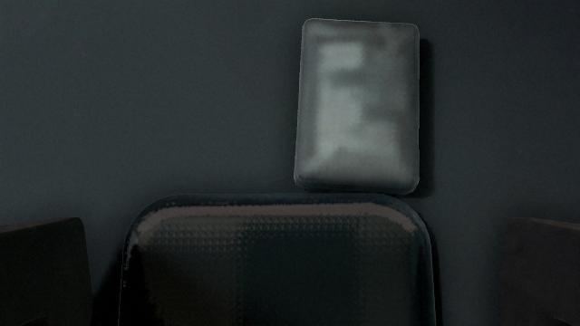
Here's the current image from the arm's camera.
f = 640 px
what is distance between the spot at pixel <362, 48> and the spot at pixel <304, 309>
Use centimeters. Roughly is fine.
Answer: 4 centimeters
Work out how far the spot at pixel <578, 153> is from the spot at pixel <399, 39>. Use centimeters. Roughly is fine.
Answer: 3 centimeters
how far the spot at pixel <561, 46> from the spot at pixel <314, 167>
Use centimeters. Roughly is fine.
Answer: 4 centimeters
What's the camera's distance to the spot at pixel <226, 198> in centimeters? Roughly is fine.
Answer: 9 centimeters
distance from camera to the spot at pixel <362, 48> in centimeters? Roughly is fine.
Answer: 9 centimeters
